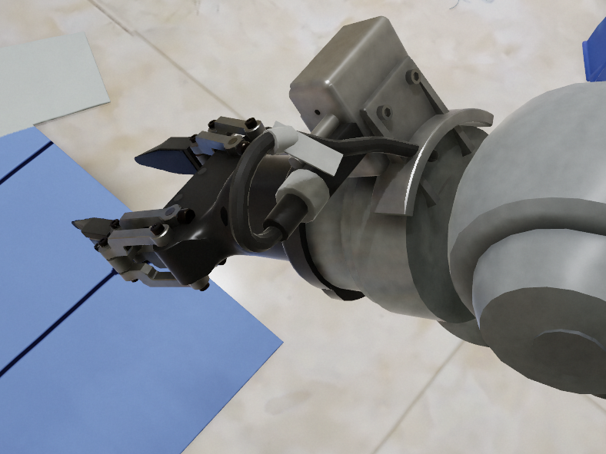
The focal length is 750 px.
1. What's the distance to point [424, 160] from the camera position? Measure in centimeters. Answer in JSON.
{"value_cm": 25.3}
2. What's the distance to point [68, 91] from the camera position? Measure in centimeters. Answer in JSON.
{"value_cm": 72.8}
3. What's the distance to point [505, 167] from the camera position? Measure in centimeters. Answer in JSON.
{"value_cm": 22.1}
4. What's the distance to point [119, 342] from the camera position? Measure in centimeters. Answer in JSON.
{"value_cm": 62.7}
